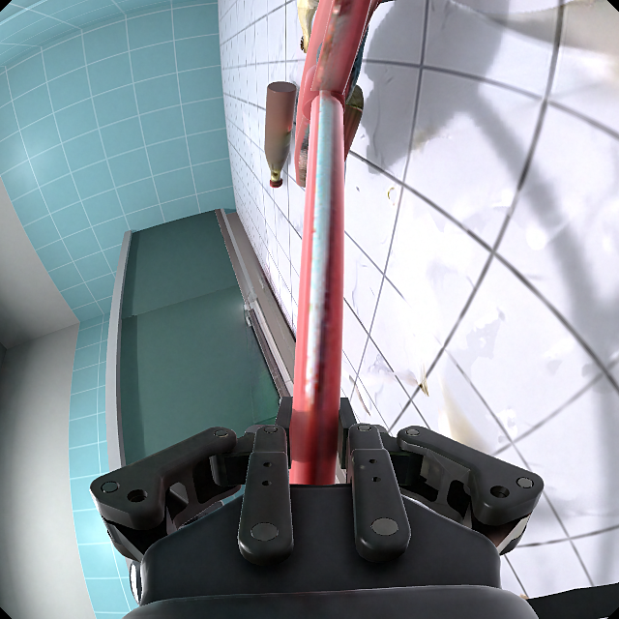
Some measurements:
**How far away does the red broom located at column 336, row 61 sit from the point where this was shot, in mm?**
144

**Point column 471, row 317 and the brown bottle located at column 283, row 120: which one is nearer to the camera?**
point column 471, row 317

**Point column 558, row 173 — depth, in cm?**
14.9

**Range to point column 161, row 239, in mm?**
1620

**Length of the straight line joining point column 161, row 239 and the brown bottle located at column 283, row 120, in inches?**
53.9

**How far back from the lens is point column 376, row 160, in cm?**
36.4

